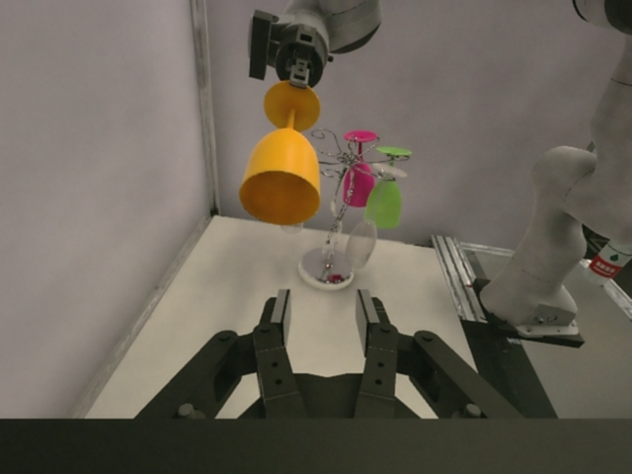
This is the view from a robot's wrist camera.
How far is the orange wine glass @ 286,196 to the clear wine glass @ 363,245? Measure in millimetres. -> 297 mm.
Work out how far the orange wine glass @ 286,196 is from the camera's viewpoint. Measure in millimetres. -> 380 mm.
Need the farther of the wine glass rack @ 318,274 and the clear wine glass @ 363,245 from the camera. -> The wine glass rack.
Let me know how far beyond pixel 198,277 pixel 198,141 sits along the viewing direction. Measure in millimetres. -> 132 mm.
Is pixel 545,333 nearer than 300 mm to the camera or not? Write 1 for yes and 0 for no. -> 0
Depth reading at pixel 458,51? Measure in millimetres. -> 751 mm.
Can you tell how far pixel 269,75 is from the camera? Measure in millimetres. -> 819 mm.
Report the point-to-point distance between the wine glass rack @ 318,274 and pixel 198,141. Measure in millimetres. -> 517 mm.
